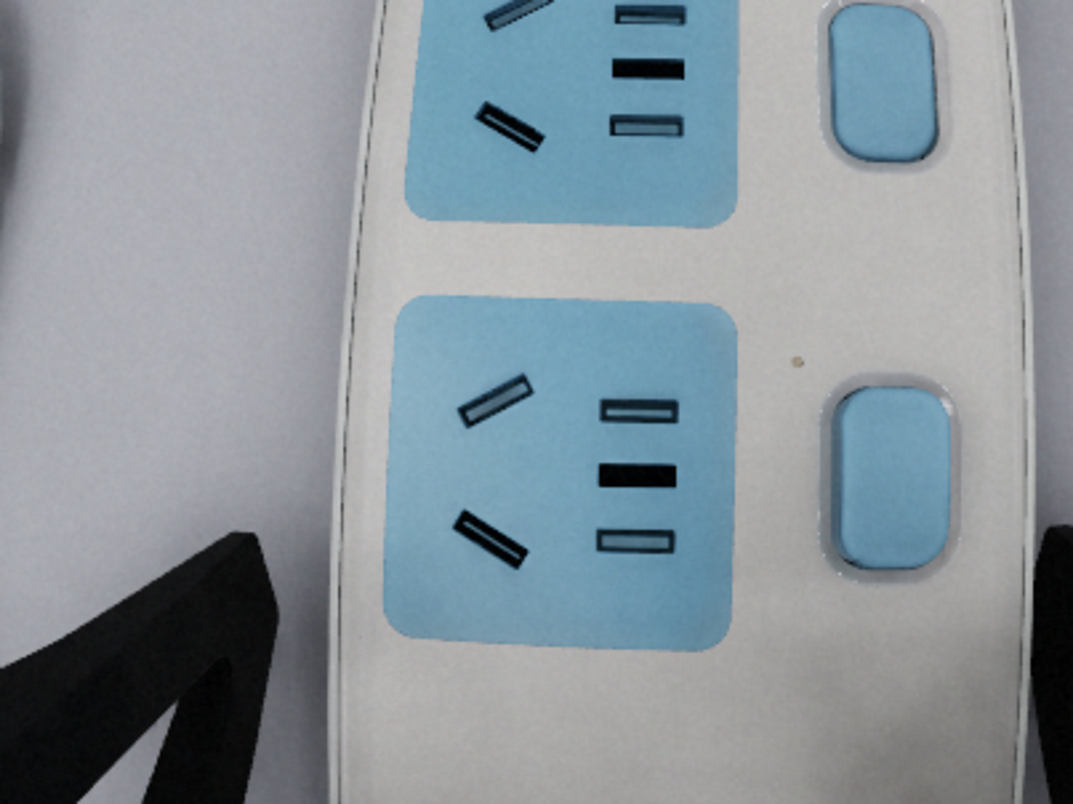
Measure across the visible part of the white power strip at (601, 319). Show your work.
Physical size ≈ 7.1 cm
Edges: (344, 312), (1032, 331)
Apparent size = sqrt((1032 - 344)^2 + (331 - 312)^2) = 688 px
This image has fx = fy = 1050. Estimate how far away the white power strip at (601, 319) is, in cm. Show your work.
Distance from the camera = focal length * physical size / apparent size = 1050 * 7.1 / 688 = 10.8 cm
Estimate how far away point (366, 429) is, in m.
0.10
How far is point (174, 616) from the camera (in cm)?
9.0
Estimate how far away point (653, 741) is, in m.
0.10
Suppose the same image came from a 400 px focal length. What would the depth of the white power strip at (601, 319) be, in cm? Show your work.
Distance from the camera = focal length * physical size / apparent size = 400 * 7.1 / 688 = 4.1 cm
